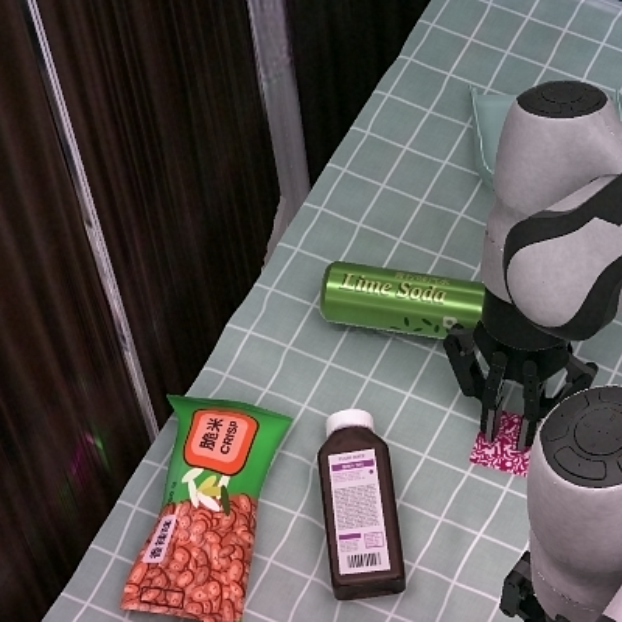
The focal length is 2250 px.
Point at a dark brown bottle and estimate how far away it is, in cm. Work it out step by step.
Position in the image: (369, 468)
Edge pixels: (350, 426), (370, 596)
Size in pixels = √((370 - 350)² + (596 - 426)²) = 171 px
True size ≈ 14.7 cm
Distance from the camera = focal length × true size / size in pixels = 2250 × 14.7 / 171 = 193.4 cm
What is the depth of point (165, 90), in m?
2.178
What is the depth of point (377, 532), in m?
1.861
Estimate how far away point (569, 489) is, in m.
1.228
